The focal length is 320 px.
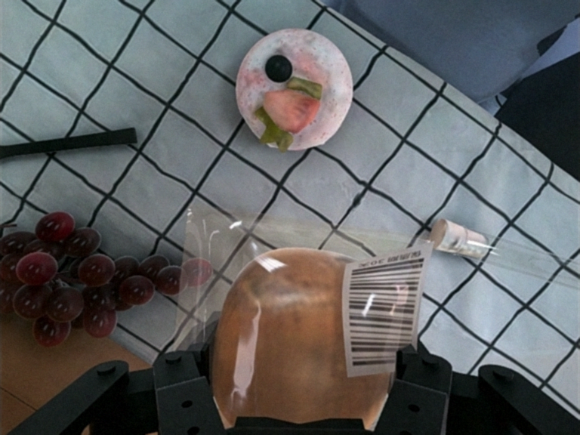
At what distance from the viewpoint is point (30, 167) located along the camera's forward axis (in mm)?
227

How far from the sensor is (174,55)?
217 mm

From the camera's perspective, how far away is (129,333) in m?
0.24

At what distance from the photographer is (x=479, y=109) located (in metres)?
0.22

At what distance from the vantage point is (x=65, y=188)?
227mm

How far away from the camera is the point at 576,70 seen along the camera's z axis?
40.1 centimetres

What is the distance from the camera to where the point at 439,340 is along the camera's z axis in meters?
0.23

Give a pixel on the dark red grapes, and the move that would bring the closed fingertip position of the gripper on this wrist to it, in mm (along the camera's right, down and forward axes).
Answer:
(118, 293), offset (-116, -3, 64)

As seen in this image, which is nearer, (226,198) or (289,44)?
(289,44)

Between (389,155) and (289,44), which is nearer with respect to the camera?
(289,44)

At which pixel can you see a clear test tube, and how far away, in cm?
(478,240), 20.6 cm

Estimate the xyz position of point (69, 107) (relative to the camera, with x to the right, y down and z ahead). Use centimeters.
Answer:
(-15.3, -7.6, 22.4)

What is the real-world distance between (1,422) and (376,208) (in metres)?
0.24

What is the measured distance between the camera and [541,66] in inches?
20.88

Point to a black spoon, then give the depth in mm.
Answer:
(124, 138), 220 mm

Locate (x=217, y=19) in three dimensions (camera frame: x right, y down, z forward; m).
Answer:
(-0.048, -0.132, 0.215)

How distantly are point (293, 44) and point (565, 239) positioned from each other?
0.729ft

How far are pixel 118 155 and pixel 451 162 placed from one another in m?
0.23

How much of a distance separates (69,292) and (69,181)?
8.3 centimetres

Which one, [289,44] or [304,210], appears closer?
[289,44]
